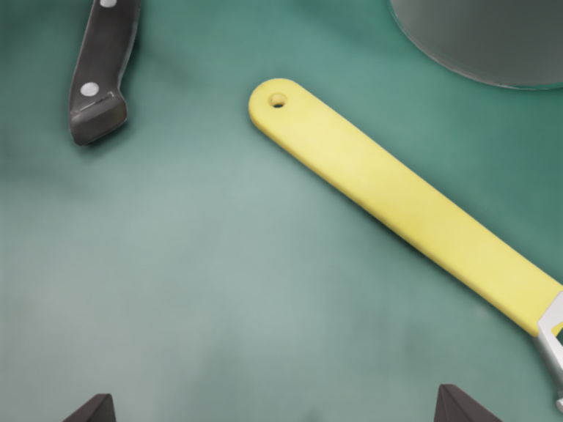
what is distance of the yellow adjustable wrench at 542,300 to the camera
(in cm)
19.0 cm.
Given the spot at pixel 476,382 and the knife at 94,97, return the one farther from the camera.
The knife at 94,97.
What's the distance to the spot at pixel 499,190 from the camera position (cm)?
21.9 cm.
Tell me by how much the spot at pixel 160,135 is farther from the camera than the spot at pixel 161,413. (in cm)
4.7 cm.
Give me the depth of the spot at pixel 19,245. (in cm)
20.9 cm.
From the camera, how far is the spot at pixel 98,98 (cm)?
21.7 cm.
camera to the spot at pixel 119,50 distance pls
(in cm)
23.1 cm.
